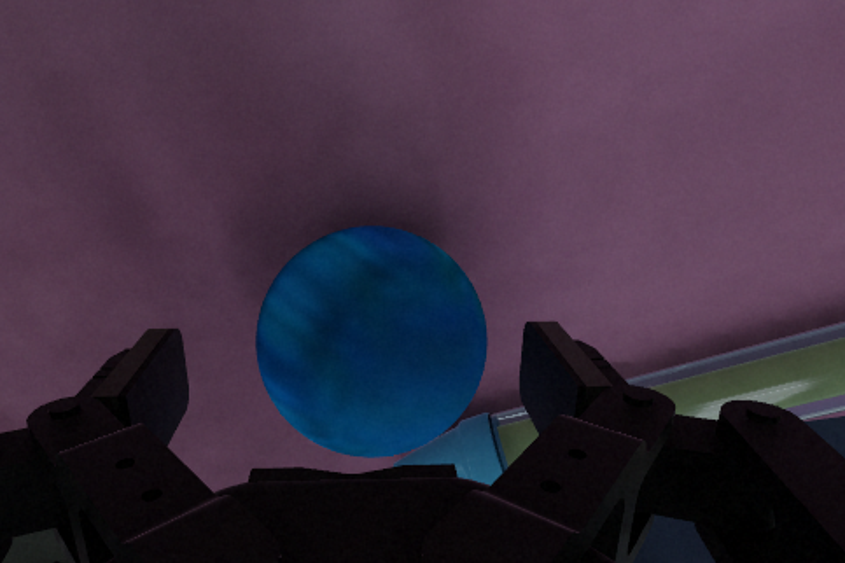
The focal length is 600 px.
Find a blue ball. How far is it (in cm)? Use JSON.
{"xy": [361, 313], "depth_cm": 13.7}
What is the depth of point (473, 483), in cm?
8.6
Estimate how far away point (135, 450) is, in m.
0.084
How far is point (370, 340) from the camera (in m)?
0.136
